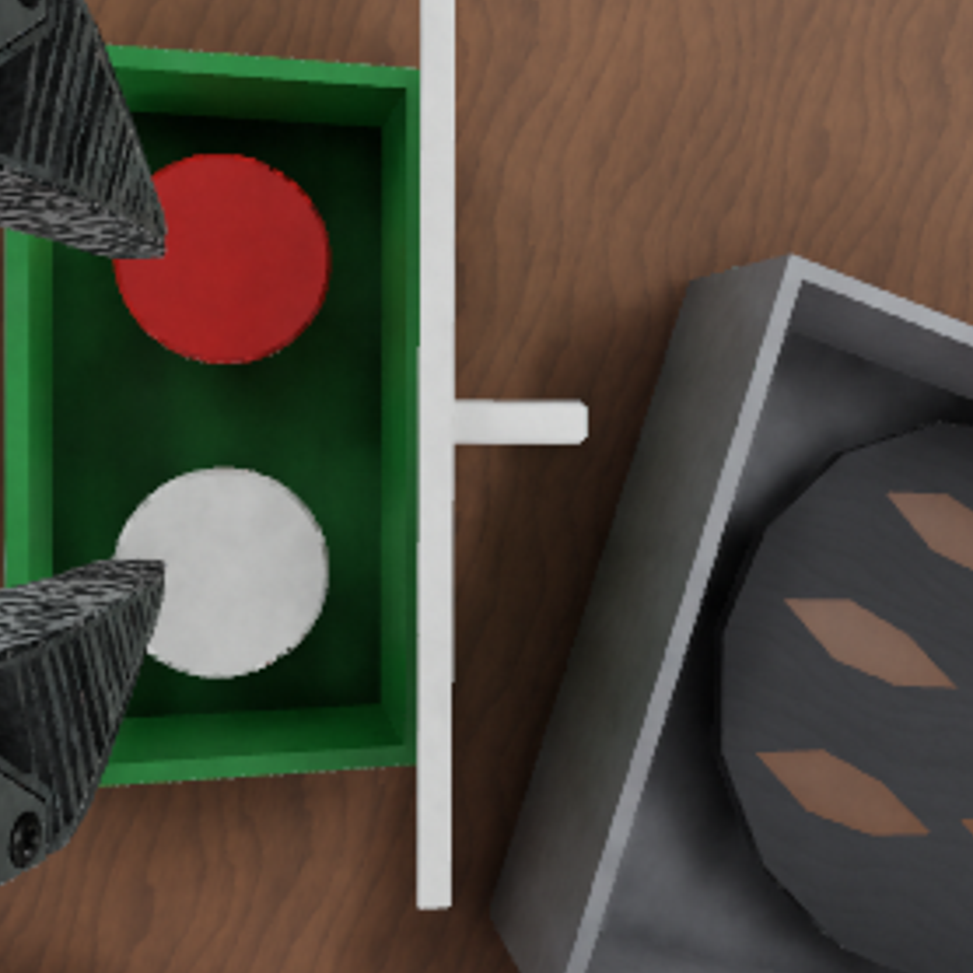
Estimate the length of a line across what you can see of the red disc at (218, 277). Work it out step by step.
Real size ~ 3.9 cm
Endpoints: (183, 356), (269, 168)
Size in pixels = sqrt((269 - 183)**2 + (356 - 168)**2) = 207 px
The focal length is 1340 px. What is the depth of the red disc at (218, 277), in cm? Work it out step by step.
Distance from the camera = focal length * real size / size in pixels = 1340 * 3.9 / 207 = 25.2 cm
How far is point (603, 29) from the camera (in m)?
0.314
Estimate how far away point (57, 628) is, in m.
0.155
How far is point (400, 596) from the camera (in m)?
0.267
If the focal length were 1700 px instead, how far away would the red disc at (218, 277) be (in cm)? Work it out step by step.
Distance from the camera = focal length * real size / size in pixels = 1700 * 3.9 / 207 = 32.0 cm
